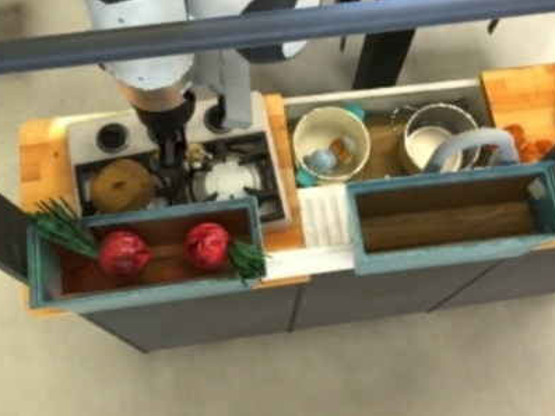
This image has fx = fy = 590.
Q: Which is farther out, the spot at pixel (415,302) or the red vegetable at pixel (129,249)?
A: the spot at pixel (415,302)
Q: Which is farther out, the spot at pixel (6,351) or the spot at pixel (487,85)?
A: the spot at pixel (6,351)
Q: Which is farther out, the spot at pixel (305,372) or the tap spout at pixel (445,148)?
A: the spot at pixel (305,372)
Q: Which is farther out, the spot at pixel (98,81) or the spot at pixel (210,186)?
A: the spot at pixel (98,81)
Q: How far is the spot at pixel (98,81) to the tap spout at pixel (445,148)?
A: 116.2 centimeters
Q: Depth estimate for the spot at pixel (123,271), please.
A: 68.5 centimeters
